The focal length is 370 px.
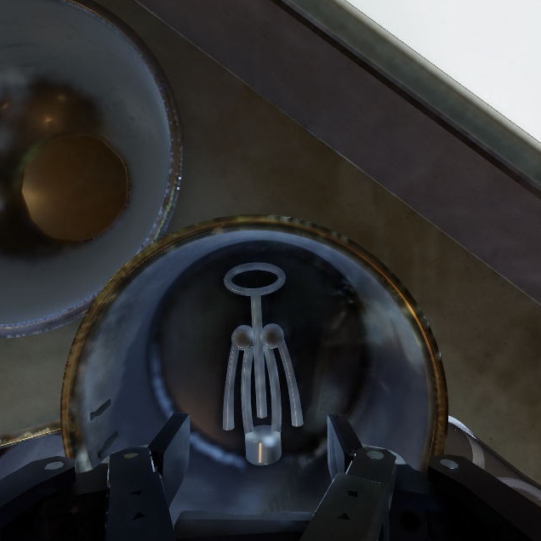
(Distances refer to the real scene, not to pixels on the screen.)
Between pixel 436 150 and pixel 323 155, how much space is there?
101mm

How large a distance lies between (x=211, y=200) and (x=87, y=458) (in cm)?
17.7

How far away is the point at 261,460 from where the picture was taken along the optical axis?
0.244m

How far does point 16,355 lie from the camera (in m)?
0.280

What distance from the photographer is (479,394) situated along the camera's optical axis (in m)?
0.273

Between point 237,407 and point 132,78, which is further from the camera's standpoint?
point 237,407

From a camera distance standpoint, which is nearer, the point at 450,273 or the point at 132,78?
the point at 132,78

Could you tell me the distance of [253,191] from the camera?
0.914ft

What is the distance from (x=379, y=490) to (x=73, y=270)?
0.816 ft

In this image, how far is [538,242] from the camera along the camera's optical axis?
0.203 meters

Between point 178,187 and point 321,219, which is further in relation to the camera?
point 321,219

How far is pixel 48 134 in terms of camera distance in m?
0.279

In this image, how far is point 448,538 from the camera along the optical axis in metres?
0.098

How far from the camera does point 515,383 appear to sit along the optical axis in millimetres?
273

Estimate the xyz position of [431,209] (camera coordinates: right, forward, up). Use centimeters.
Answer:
(11.3, 25.7, 4.3)

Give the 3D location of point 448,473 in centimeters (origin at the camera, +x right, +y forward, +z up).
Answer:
(4.6, 9.8, -5.2)

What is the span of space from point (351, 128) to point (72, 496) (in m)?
0.223
